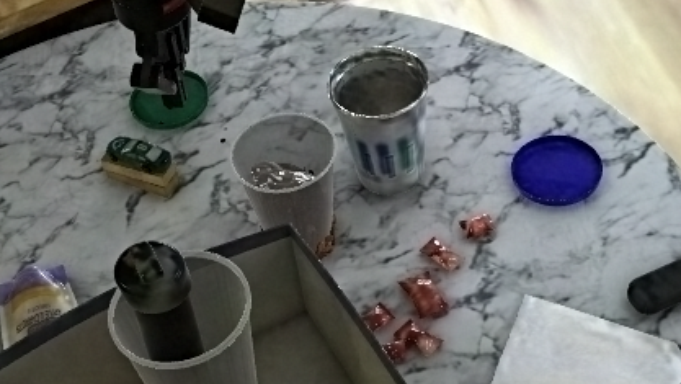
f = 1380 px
Question: Find the real distance, not the image one, between the spot at pixel [423, 263] and the steel tumbler located at [378, 100]. (in centimetres) A rough figure will do.
Answer: 17

Question: Give me the depth of the steel tumbler located at [378, 100]. (in centimetres) A rough figure will do.
Answer: 136

Question: I want to know how far the spot at pixel [476, 110] is from the camera. (in centimetres) A rough figure will do.
Answer: 143

Question: How far is the spot at pixel [8, 260] from me, looking through this camera? (in centimetres) A rough figure will do.
Answer: 136

Question: Could you check if the spot at pixel [338, 178] is closer to the camera than 89 cm?
Answer: nope

Question: Tell me how far into the scene the spot at pixel [276, 80] sits, measured from the camera. (in centimetres) A rough figure will do.
Answer: 149

